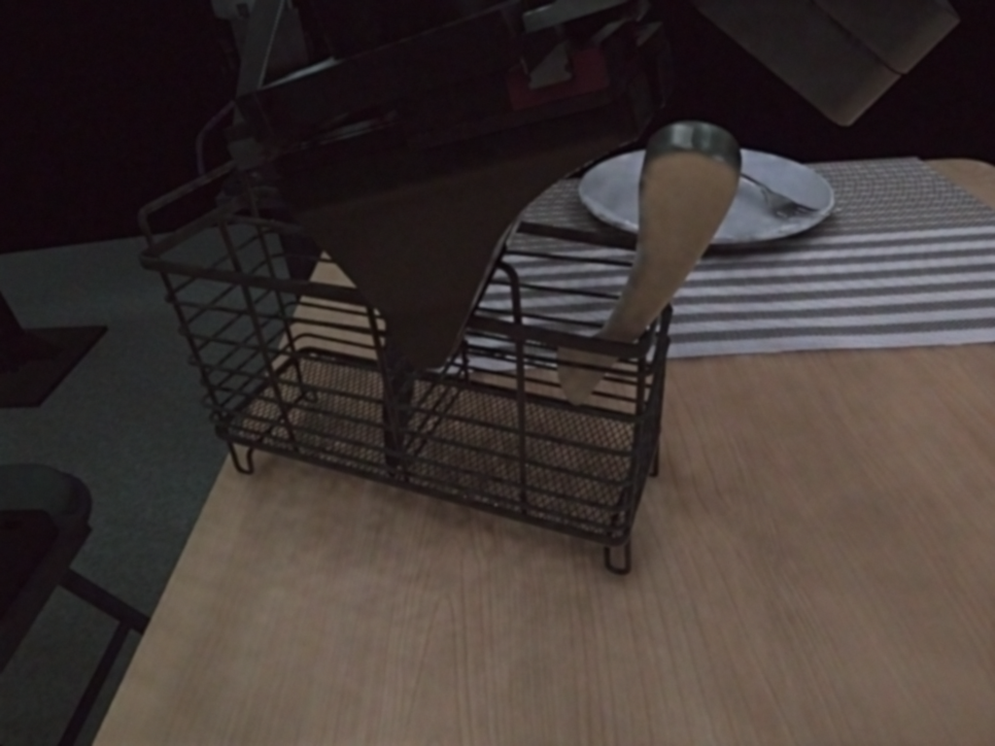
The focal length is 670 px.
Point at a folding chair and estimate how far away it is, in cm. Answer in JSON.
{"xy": [102, 595], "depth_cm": 80.1}
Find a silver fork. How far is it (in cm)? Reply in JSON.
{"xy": [783, 202], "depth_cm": 54.7}
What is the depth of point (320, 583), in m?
0.29
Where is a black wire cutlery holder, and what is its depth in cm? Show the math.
Position in the image: (635, 482)
Edge pixels: (165, 296), (660, 436)
Span in pixels = √((660 - 165)² + (436 - 296)²) = 514 px
True span ≈ 21.1 cm
Distance = focal length × true span / span in pixels = 670 × 21.1 / 514 = 27.5 cm
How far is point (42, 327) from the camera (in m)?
1.67
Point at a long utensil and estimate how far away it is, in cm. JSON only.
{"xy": [692, 172], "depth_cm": 11.4}
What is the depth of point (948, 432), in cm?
34.5
